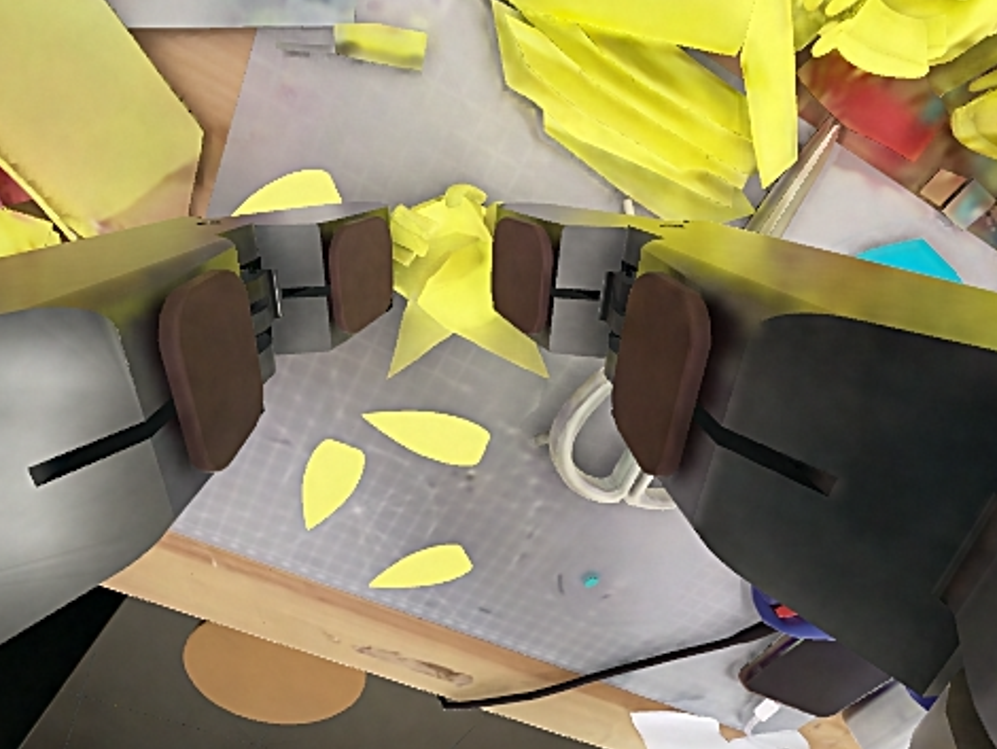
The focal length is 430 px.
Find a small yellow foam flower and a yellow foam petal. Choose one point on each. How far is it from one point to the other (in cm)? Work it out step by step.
Small yellow foam flower: at (457, 274), depth: about 13.6 cm
Yellow foam petal: at (438, 436), depth: about 20.4 cm
Difference in the image plane: about 6.7 cm
Depth difference = 20.4 - 13.6 = 6.8 cm
Total distance = sqrt(difference in the image plane^2 + depth difference^2) = sqrt(6.7^2 + 6.8^2) = 9.5 cm
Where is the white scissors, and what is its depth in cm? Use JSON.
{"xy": [578, 406], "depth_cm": 17.6}
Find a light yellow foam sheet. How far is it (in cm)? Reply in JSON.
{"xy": [68, 115], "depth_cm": 14.6}
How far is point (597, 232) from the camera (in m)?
0.100
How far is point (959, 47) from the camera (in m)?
0.124
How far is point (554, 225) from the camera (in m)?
0.104
